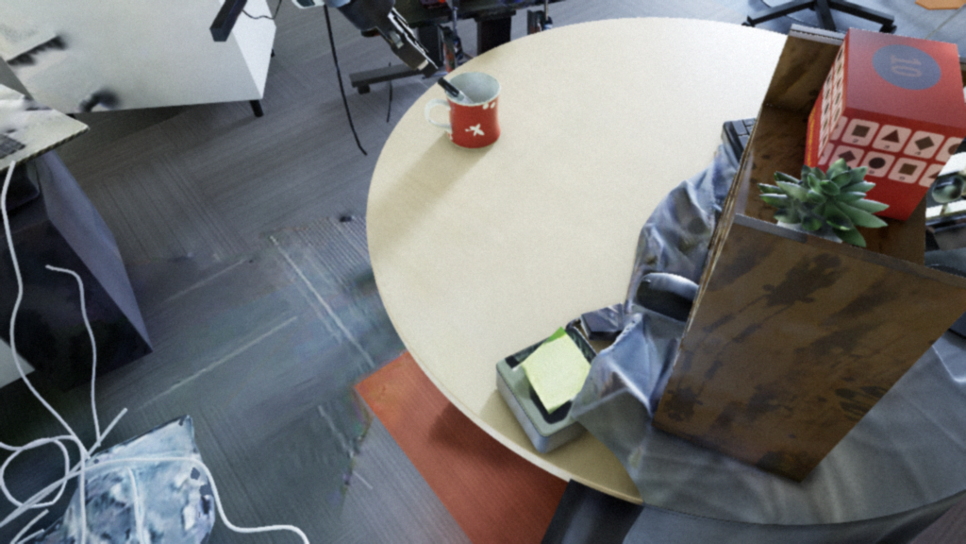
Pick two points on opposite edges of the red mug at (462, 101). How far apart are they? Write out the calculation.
True size ≈ 12.5 cm
Opposite edges: (462, 72), (462, 148)
Apparent size = 148 - 72 = 76 px
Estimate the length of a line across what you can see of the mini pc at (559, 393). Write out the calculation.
True size ≈ 11.9 cm
Opposite edges: (533, 344), (581, 434)
Apparent size = √((581 - 533)² + (434 - 344)²) = 102 px
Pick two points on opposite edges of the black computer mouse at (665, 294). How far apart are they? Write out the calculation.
True size ≈ 5.8 cm
Opposite edges: (659, 313), (672, 274)
Apparent size = √((672 - 659)² + (313 - 274)²) = 41 px
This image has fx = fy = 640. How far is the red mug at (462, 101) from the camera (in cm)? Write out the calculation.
Depth = focal length · true size / apparent size = 640 · 12.5 / 76 = 105.3 cm
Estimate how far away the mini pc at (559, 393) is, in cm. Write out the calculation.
Depth = focal length · true size / apparent size = 640 · 11.9 / 102 = 74.7 cm
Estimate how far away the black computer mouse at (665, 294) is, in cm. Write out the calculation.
Depth = focal length · true size / apparent size = 640 · 5.8 / 41 = 90.5 cm
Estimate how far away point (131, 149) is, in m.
2.25
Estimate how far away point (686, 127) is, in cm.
111.8
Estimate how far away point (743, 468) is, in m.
0.72
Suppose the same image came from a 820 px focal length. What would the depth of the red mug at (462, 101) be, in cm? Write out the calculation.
Depth = focal length · true size / apparent size = 820 · 12.5 / 76 = 134.9 cm
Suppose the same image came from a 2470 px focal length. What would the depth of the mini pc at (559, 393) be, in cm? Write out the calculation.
Depth = focal length · true size / apparent size = 2470 · 11.9 / 102 = 288.2 cm
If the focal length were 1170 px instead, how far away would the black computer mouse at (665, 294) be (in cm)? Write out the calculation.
Depth = focal length · true size / apparent size = 1170 · 5.8 / 41 = 165.5 cm
